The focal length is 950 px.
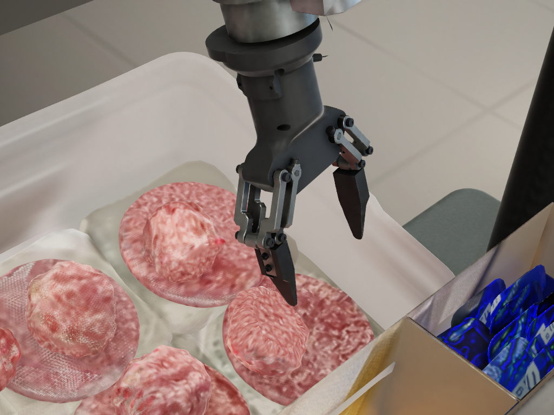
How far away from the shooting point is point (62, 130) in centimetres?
88.6

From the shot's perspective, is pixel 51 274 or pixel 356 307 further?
pixel 356 307

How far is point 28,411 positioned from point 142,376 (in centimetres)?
10.0

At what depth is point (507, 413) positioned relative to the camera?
66.0 centimetres

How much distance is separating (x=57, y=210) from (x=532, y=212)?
0.735m

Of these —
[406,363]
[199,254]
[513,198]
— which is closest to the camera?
[406,363]

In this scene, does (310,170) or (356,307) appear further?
(356,307)

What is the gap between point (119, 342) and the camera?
80.9 centimetres

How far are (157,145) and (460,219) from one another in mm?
967

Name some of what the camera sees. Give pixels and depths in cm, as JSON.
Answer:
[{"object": "raw red meat portion", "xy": [76, 302], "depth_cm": 77.1}]

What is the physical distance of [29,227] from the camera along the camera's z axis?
91.9 centimetres

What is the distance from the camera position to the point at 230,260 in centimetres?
89.0

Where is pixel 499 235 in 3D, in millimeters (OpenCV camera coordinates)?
(341, 43, 1457)

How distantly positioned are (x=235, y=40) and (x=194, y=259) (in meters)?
0.282

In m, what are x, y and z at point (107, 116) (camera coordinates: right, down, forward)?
(-0.163, -0.087, 0.916)

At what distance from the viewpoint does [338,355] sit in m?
0.851

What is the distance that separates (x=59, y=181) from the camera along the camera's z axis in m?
0.916

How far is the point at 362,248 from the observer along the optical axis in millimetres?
873
